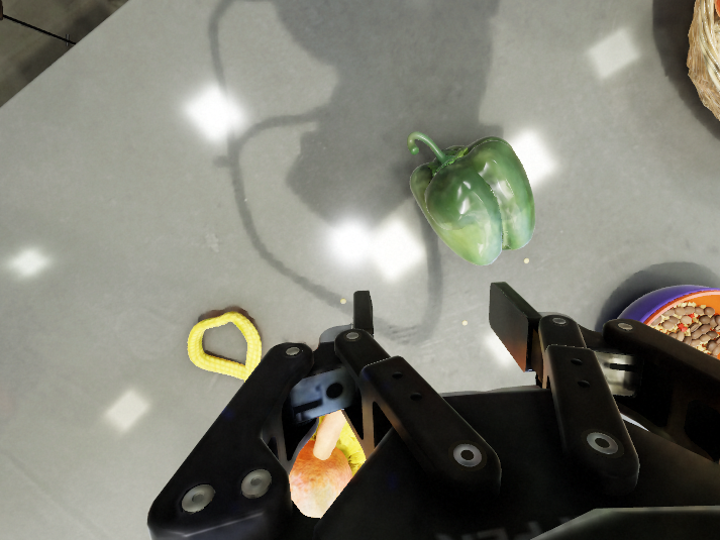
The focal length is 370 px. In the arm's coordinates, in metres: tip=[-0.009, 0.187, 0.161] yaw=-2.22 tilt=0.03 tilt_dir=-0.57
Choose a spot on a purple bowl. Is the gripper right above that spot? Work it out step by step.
Purple bowl: at (642, 313)
Where the gripper would land: (393, 232)
Error right in the picture: about 0.203 m
Error up in the picture: about -0.072 m
Picture right, in the arm's axes = (cos(yaw), sin(yaw)) = (cos(-2.22), sin(-2.22)) = (-0.605, -0.797)
Picture up, in the arm's axes = (-sin(yaw), cos(yaw)) = (0.797, -0.605)
Move = error right * picture right + error up * picture up = 0.203 * (-0.605, -0.797) + (-0.072) * (0.797, -0.605) = (-0.180, -0.118) m
Goal = tip + move = (-0.009, 0.187) + (-0.180, -0.118) = (-0.189, 0.069) m
Distance to move = sqrt((-0.180)^2 + (-0.118)^2) = 0.215 m
Lined up (within 0.02 m)? 0.215 >= 0.02, so no
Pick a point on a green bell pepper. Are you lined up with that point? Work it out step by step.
Green bell pepper: at (465, 210)
Where the gripper would land: (393, 232)
Error right in the picture: about 0.040 m
Error up in the picture: about 0.029 m
Picture right, in the arm's axes = (cos(yaw), sin(yaw)) = (cos(-2.22), sin(-2.22)) = (-0.605, -0.797)
Picture up, in the arm's axes = (-sin(yaw), cos(yaw)) = (0.797, -0.605)
Move = error right * picture right + error up * picture up = 0.040 * (-0.605, -0.797) + 0.029 * (0.797, -0.605) = (-0.001, -0.049) m
Goal = tip + move = (-0.009, 0.187) + (-0.001, -0.049) = (-0.010, 0.138) m
Distance to move = sqrt((-0.001)^2 + (-0.049)^2) = 0.049 m
Lined up (within 0.02 m)? 0.049 >= 0.02, so no
